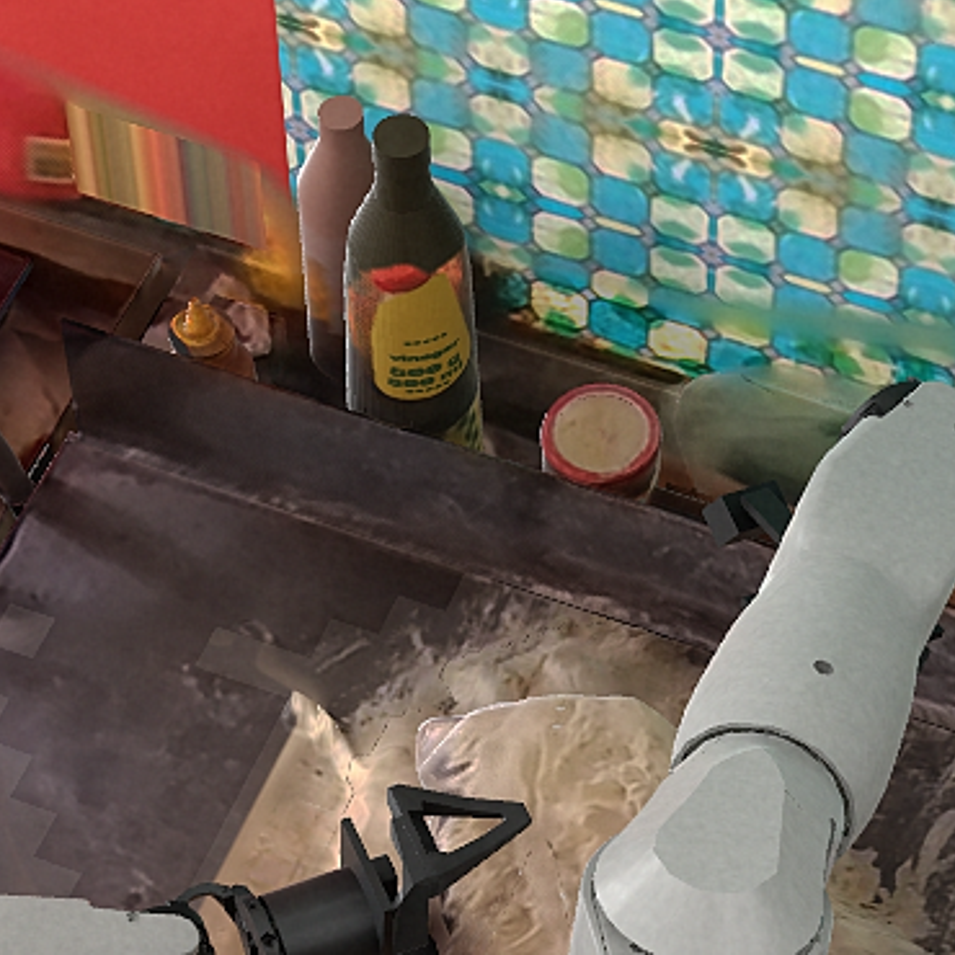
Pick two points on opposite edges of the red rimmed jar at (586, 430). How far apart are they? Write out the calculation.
Real size ≈ 7.4 cm
Endpoints: (545, 418), (660, 453)
Apparent size = sqrt((660 - 545)^2 + (453 - 418)^2) = 120 px
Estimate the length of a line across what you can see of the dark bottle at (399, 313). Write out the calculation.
Real size ≈ 7.8 cm
Endpoints: (346, 317), (474, 308)
Apparent size = sqrt((474 - 346)^2 + (317 - 308)^2) = 128 px
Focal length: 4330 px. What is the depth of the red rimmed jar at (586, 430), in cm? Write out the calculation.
Distance = focal length * real size / apparent size = 4330 * 7.4 / 120 = 267.0 cm
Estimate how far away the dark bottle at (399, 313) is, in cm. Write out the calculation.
Distance = focal length * real size / apparent size = 4330 * 7.8 / 128 = 263.9 cm
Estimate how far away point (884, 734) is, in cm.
213.1
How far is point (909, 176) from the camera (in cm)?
255.0
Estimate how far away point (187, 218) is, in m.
2.875
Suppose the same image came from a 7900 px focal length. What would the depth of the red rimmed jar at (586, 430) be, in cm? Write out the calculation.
Distance = focal length * real size / apparent size = 7900 * 7.4 / 120 = 487.2 cm
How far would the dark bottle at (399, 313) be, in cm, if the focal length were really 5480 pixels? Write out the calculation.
Distance = focal length * real size / apparent size = 5480 * 7.8 / 128 = 333.9 cm
